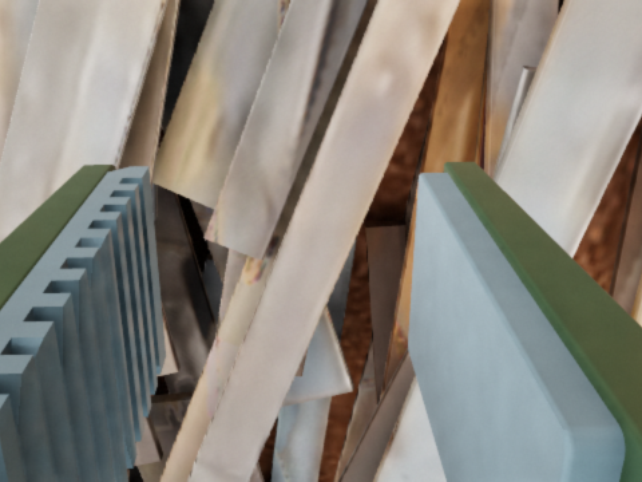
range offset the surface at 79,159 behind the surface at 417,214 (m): 0.11
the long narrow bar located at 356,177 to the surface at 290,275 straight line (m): 0.04
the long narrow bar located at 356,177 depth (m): 0.21
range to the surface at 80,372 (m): 0.05
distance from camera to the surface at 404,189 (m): 0.26
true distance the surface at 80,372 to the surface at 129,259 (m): 0.02
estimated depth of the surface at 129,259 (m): 0.07
